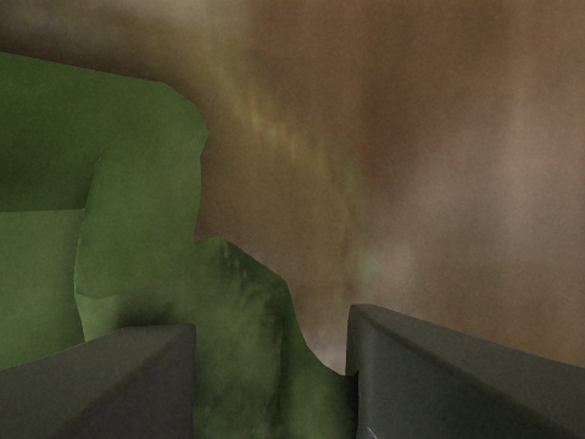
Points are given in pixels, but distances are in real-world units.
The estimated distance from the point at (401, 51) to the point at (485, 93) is 1.1 centimetres.
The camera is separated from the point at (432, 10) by 7.7 centimetres.
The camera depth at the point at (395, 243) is 9.2 centimetres.
